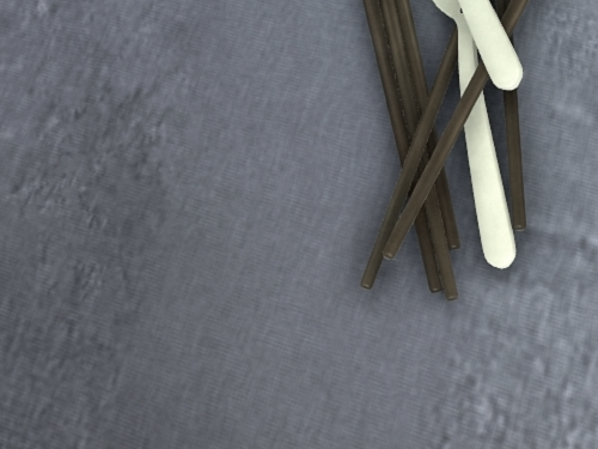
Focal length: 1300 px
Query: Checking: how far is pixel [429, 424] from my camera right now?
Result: 427 millimeters.
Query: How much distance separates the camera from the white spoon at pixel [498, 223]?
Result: 437 millimeters.
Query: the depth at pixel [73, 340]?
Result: 446 millimeters.
